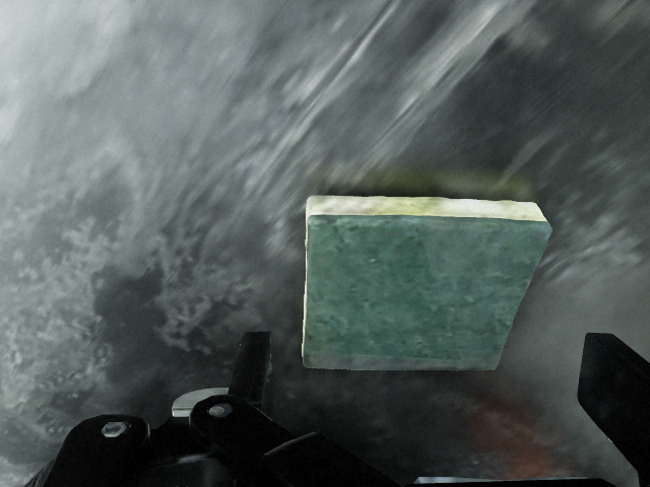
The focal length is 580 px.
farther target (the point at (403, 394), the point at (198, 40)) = point at (403, 394)
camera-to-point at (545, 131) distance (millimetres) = 179
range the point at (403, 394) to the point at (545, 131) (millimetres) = 137
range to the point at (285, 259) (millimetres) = 210
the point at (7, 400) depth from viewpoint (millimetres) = 262
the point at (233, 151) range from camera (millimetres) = 182
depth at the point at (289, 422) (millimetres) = 275
